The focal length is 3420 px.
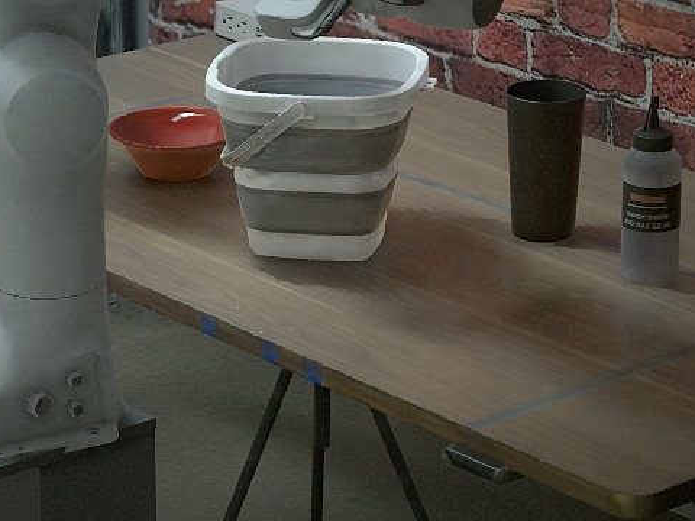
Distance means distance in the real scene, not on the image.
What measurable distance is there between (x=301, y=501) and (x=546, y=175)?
160.5 centimetres

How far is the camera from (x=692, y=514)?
5.234 metres

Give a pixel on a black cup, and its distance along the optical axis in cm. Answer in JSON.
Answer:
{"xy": [543, 132], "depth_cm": 377.5}

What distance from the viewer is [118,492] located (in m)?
3.334

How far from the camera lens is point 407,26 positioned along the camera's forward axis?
4.417m

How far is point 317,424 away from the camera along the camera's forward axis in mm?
4804

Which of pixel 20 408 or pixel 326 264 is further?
pixel 326 264

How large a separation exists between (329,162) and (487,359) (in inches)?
13.36

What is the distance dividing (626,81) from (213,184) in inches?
20.60

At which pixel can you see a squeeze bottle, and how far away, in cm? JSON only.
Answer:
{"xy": [652, 183], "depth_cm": 365.6}

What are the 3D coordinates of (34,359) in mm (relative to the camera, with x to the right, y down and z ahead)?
(-297, 94, 3245)

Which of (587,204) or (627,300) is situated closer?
(627,300)

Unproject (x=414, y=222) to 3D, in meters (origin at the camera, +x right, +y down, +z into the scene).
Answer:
(0.077, -0.044, 3.897)

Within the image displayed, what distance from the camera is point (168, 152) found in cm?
398.7

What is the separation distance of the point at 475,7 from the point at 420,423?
1.395 ft

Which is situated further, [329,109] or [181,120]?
[181,120]

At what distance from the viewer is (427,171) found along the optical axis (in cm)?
407.1

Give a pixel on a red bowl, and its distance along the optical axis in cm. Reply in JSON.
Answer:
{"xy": [177, 158], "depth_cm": 399.9}

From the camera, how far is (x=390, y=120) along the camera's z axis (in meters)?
3.698

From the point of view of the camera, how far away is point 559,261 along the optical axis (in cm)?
377.4
